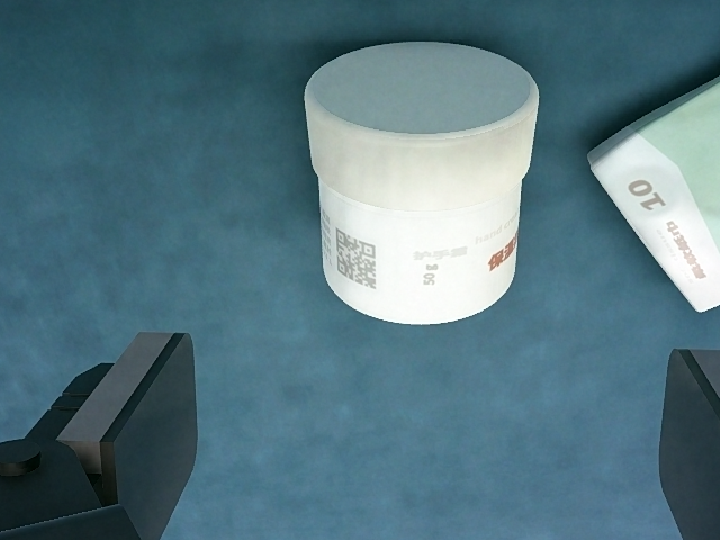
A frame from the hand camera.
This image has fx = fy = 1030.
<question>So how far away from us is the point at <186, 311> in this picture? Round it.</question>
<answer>Roughly 31 cm.</answer>
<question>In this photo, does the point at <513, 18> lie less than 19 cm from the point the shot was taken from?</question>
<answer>no</answer>
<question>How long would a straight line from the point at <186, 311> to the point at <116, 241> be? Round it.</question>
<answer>About 3 cm, straight-line.</answer>
